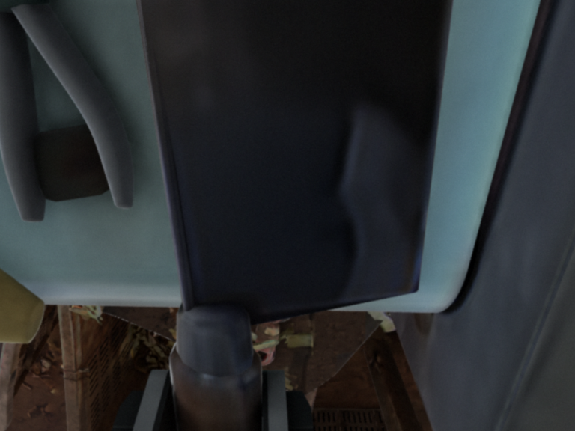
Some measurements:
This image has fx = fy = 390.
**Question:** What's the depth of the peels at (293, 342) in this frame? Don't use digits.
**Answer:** Four hundred ninety-eight millimetres.

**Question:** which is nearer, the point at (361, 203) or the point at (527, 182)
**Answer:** The point at (361, 203).

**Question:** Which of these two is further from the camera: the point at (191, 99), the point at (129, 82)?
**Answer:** The point at (129, 82).

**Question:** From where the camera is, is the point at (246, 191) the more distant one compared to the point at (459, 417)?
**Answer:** No.

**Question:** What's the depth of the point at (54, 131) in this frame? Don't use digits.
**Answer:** One hundred forty-seven millimetres.

